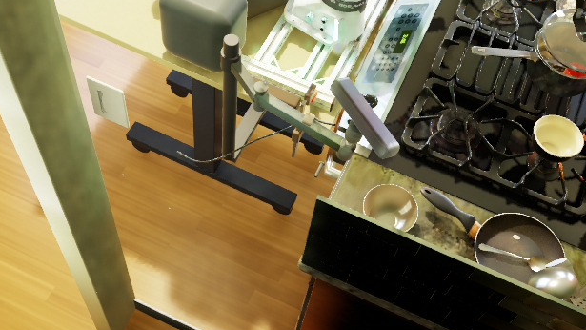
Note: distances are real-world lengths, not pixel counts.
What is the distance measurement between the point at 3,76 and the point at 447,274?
83.8 cm

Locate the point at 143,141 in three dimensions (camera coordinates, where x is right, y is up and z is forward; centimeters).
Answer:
(-54.1, 8.5, 259.6)

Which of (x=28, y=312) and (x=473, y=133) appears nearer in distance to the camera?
(x=473, y=133)

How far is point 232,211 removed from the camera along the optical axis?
2.618 m

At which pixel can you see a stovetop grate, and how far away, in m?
(573,211), 1.637 m

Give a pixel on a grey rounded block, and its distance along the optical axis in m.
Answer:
(191, 12), 1.729 m

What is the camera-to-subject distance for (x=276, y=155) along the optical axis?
2755 millimetres

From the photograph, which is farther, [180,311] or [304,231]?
[304,231]

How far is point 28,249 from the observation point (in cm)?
247.3

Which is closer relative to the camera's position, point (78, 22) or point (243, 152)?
point (78, 22)

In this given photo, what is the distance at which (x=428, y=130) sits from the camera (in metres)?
1.756

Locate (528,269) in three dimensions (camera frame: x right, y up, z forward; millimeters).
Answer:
(516, -229, 1582)

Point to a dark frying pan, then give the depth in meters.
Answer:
(546, 243), 1.609 meters

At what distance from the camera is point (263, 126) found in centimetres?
281.9

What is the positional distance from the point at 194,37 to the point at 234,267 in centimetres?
98.8

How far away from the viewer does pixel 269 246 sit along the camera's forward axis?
8.399 ft

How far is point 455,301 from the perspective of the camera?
4.567ft

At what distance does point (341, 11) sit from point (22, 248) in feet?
4.600

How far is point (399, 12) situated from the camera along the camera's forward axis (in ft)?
6.579

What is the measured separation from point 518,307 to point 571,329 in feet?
0.316
